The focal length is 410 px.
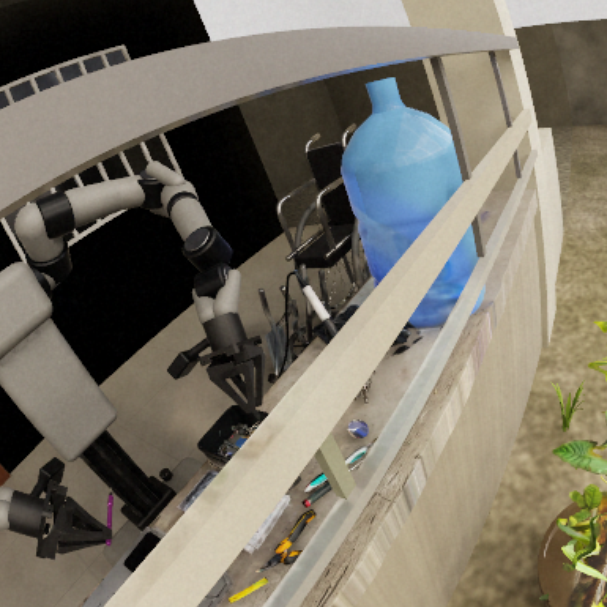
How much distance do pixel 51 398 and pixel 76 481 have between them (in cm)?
131.6

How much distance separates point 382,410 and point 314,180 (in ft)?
4.396

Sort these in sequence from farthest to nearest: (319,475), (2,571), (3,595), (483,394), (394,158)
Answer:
(2,571), (3,595), (483,394), (394,158), (319,475)

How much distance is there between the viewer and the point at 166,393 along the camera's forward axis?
207.7 cm

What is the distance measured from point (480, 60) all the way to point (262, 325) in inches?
68.41

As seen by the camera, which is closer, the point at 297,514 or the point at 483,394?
the point at 297,514

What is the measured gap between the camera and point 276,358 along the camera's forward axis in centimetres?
159.1

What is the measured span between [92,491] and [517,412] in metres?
1.814

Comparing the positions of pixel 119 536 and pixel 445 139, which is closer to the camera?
pixel 445 139

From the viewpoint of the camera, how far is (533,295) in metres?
1.342

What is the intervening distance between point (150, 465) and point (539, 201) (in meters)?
1.894

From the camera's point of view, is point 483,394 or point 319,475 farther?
point 483,394

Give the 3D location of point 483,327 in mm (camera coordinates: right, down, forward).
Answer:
(352, 41, 752)

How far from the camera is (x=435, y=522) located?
68.8 centimetres

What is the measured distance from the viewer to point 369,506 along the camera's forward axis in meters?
0.507

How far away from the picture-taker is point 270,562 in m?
0.471

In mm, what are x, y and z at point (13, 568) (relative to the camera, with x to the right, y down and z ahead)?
(-1342, 1153, 1254)

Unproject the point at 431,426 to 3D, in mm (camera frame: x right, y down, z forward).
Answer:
(198, 187, 592)

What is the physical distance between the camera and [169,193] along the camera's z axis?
2.443 feet

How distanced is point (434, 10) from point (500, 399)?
126.3cm

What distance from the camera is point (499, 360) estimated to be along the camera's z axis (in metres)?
0.949

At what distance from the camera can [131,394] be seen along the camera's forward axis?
220.6cm

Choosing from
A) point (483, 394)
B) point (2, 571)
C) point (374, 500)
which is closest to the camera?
point (374, 500)
